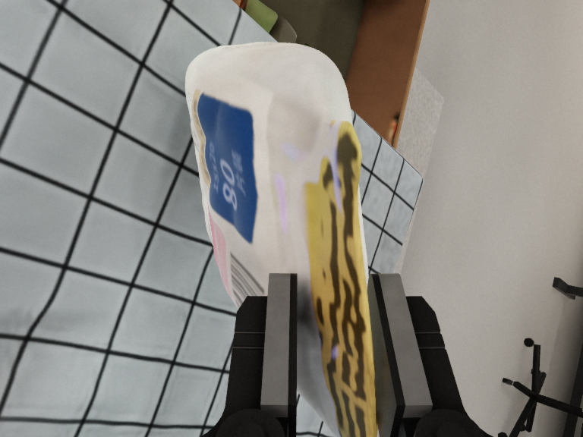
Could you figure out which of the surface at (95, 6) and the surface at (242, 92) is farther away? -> The surface at (95, 6).
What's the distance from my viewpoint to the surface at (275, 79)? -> 5.2 inches.
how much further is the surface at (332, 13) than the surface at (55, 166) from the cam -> 27.0 inches.
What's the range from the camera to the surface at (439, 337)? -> 4.5 inches.
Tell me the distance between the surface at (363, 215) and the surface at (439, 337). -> 14.2 inches.
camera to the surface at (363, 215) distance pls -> 18.6 inches.
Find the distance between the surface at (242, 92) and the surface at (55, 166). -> 6.0 inches.
